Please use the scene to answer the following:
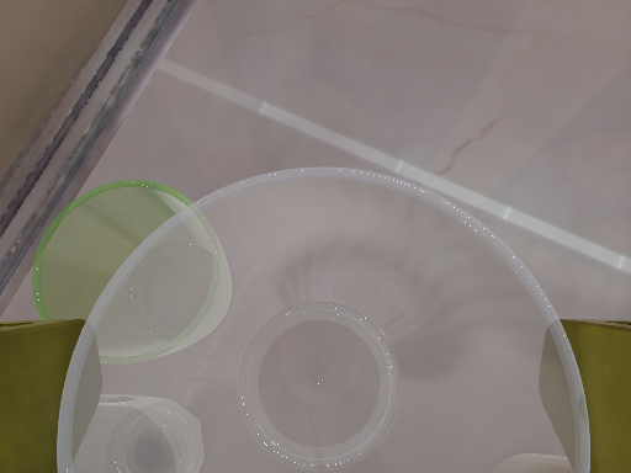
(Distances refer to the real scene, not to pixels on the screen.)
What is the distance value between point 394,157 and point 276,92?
0.083 meters

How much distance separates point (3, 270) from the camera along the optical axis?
0.284 metres

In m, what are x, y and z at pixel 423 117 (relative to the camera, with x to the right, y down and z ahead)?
(0.066, -0.072, 0.292)

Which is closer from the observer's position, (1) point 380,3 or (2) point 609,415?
(2) point 609,415

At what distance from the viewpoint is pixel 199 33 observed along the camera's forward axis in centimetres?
30.7

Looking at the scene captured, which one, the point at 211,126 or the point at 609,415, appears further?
the point at 211,126

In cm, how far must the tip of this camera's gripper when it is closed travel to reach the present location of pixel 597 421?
4.1

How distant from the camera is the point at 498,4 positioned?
31.0cm

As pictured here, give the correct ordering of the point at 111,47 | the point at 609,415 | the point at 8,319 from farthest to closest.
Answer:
the point at 111,47 → the point at 8,319 → the point at 609,415

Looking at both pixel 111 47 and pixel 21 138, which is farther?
pixel 111 47

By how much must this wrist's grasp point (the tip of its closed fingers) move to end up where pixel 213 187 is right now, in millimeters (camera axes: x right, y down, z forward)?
(-61, -48, 201)

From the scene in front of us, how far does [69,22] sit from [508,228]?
313 millimetres

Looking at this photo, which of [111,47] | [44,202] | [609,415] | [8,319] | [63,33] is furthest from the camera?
[111,47]

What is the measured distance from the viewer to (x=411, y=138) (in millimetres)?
289

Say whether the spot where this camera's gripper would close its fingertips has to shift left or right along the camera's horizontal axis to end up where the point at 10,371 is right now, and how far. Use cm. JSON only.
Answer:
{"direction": "left", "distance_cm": 3.7}

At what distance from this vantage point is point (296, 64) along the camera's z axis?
0.301 meters

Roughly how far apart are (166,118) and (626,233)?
0.279m

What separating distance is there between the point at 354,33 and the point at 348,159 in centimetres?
8.6

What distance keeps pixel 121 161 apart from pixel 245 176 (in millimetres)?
76

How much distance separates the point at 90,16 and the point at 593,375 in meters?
0.378

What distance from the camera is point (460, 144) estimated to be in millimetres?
288

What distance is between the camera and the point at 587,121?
11.44 inches

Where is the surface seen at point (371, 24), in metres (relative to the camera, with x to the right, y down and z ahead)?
(0.036, -0.137, 0.308)

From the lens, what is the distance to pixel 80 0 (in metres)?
0.323

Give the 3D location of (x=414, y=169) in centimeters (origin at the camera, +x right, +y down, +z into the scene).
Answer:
(5.9, -4.0, 28.4)

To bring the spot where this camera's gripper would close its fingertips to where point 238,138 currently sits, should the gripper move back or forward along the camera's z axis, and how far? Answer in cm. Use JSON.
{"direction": "forward", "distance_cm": 20.8}

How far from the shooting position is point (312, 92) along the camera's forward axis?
29.7 centimetres
